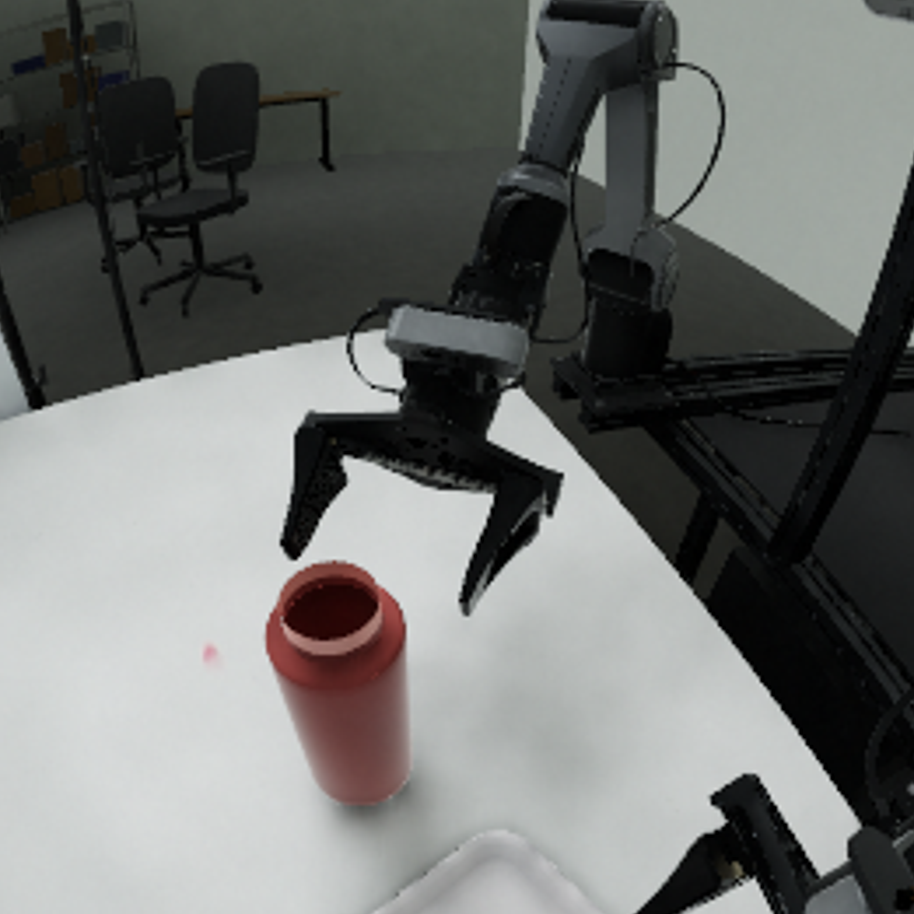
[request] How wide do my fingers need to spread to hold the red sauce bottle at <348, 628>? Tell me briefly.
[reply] Maybe 63 mm.
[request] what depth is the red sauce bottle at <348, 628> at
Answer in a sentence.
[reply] The red sauce bottle at <348, 628> sits about 356 mm away.
